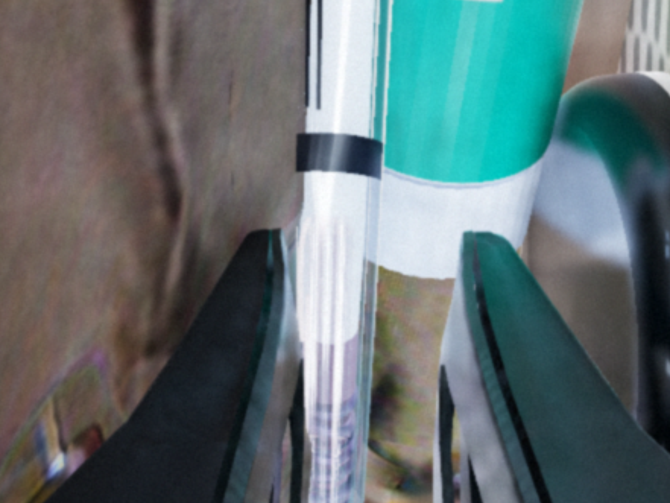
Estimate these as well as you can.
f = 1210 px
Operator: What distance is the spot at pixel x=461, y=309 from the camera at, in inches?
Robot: 3.9 inches
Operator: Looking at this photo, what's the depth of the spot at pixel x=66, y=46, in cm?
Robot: 8.1 centimeters
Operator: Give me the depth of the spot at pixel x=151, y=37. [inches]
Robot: 3.4 inches
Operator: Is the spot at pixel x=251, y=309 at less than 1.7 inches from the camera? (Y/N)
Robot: N
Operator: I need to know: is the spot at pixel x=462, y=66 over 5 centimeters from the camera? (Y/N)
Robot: Y
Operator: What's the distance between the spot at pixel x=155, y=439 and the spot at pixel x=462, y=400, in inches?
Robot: 1.1 inches
